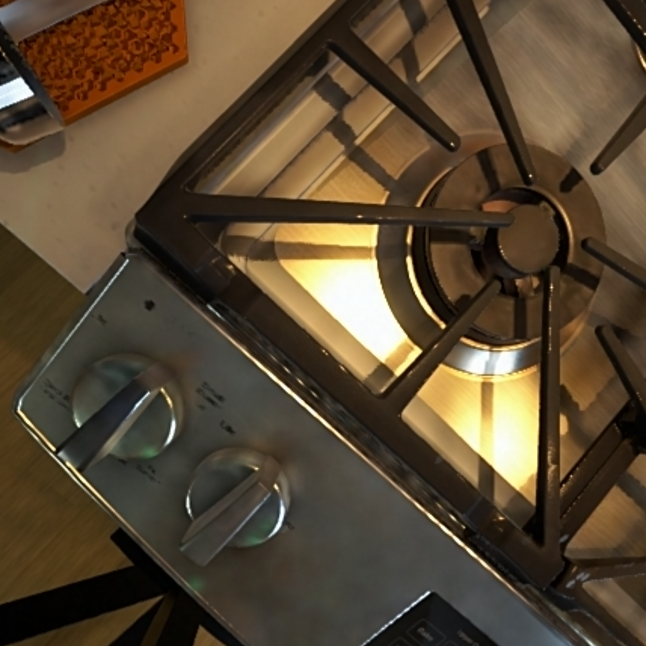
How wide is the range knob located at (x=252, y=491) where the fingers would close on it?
5.2 cm
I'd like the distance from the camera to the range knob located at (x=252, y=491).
22.4 cm
